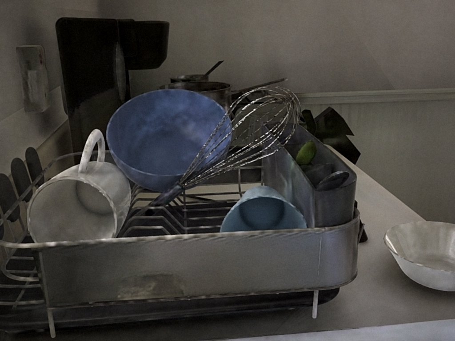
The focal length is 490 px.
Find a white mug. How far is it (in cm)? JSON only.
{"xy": [81, 197], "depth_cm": 64.3}
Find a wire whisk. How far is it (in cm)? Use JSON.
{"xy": [177, 185], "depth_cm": 60.4}
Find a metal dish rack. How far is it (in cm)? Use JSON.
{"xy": [128, 277], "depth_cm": 44.6}
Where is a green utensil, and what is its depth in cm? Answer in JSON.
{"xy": [308, 155], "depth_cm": 52.7}
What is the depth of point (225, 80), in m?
1.976
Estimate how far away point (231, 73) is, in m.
1.971
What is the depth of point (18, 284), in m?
0.556
